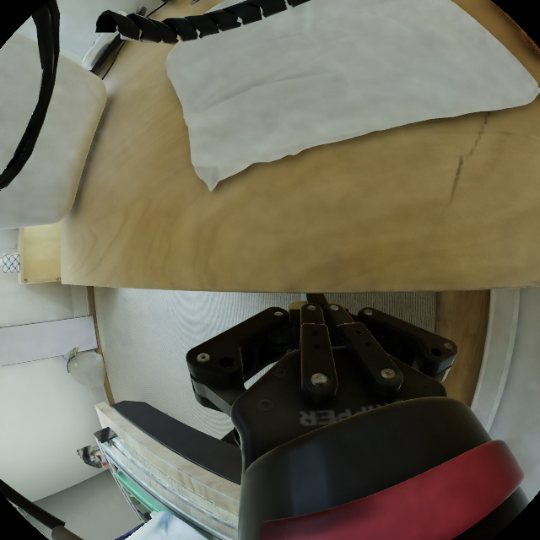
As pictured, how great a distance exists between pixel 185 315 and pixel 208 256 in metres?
1.171

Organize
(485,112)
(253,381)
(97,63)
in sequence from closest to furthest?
(485,112) → (97,63) → (253,381)

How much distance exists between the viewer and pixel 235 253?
119mm

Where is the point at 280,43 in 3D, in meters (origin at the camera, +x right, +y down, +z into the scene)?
(0.006, -0.139, 0.101)

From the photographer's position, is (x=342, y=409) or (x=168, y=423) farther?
(x=168, y=423)

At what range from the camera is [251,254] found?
0.378 ft

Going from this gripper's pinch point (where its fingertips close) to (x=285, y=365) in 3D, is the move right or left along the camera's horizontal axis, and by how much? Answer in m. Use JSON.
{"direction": "left", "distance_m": 0.022}

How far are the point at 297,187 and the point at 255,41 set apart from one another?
0.112m

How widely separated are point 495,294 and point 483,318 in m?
0.095

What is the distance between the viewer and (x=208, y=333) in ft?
3.684

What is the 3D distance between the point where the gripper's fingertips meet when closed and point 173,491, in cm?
32.9

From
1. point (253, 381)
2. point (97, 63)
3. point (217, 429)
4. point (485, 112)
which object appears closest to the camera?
point (485, 112)

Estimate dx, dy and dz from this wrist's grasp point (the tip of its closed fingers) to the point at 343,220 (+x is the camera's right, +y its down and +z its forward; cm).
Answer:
(0.2, -3.8, -7.8)

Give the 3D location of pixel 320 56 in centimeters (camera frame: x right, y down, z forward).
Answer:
(2.7, -11.5, 9.1)

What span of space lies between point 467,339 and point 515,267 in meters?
0.850

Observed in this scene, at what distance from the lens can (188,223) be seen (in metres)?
0.135

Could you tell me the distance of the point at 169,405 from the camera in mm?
1332

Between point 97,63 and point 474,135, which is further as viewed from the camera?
point 97,63

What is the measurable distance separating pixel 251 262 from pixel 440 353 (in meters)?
0.099

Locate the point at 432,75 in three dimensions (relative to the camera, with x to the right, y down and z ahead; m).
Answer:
(0.075, -0.090, 0.067)

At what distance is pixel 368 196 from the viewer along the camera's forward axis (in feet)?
0.293

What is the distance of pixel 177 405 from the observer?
50.69 inches

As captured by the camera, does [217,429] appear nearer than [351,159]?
No

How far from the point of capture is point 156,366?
1357 millimetres

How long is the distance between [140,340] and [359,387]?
169.0cm

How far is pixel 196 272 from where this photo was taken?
0.132 metres

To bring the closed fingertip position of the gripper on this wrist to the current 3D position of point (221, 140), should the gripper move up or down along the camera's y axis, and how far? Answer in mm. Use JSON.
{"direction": "up", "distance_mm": 90}
